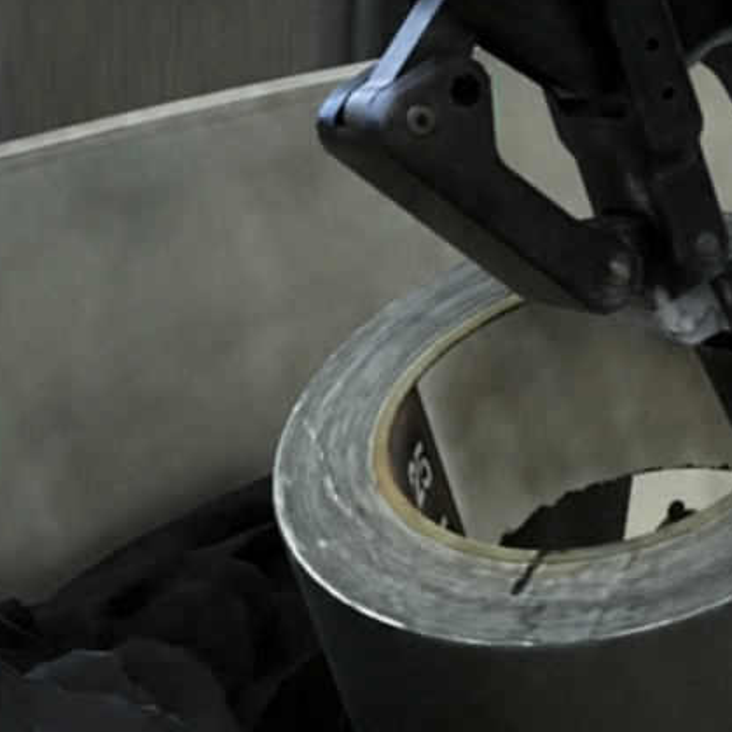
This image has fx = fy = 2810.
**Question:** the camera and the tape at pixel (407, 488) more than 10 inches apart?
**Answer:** Yep

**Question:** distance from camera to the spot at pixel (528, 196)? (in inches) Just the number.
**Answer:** 19.0

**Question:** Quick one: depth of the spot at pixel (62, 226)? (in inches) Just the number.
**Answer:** 25.0

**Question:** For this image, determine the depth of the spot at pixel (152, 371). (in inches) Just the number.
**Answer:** 26.3

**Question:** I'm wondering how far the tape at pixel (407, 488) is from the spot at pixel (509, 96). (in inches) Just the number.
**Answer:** 8.2

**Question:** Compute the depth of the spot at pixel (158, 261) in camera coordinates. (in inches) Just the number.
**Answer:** 25.9

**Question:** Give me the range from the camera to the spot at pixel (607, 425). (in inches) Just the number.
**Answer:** 21.9

